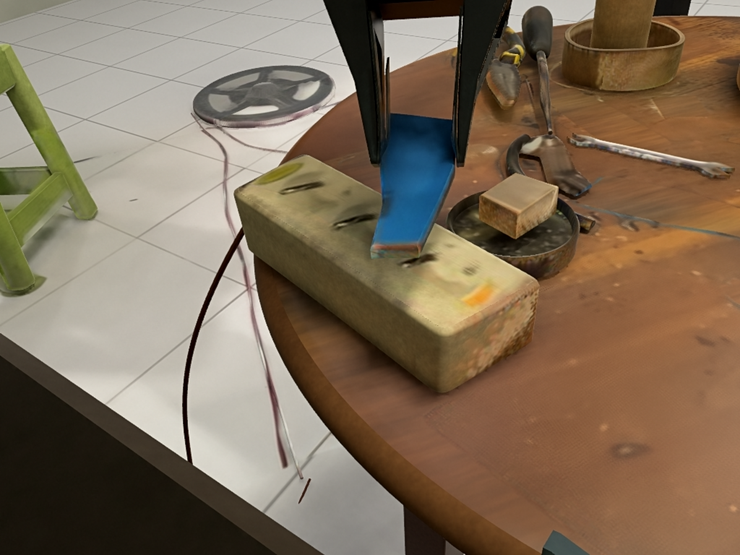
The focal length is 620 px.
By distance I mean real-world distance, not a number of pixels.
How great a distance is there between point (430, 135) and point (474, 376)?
11.0 centimetres

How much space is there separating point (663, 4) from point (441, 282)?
0.632 meters

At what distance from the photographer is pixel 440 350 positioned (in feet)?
0.780

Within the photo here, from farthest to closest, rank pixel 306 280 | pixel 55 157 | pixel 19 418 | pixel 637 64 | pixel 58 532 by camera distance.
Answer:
pixel 55 157 → pixel 637 64 → pixel 306 280 → pixel 19 418 → pixel 58 532

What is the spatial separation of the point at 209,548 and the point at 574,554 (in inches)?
3.72

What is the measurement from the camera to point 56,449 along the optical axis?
191mm

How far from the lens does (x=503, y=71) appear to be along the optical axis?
47.8 cm

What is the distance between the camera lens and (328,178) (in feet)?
1.064

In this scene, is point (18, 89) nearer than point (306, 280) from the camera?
No

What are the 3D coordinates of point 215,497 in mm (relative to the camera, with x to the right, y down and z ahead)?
(-44, 63, 177)

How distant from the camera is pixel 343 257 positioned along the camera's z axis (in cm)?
27.2

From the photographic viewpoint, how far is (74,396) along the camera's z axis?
0.214m

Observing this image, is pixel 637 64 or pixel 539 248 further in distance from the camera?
pixel 637 64

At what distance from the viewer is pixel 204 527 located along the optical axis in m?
0.166

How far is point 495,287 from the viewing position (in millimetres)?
249

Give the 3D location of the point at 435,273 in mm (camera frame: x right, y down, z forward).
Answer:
(27, -2, 258)

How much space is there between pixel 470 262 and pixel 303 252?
0.262ft

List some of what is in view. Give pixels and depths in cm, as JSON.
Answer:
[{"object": "yellow black pliers", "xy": [497, 80], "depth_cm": 46.6}, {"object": "cream power strip", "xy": [441, 310], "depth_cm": 24.0}, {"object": "blue strip", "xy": [405, 188], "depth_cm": 25.2}, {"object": "brown tape roll", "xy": [657, 70], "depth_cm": 46.1}, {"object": "small beige block", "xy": [526, 205], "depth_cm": 30.0}, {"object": "silver wrench", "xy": [695, 165], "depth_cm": 37.2}]
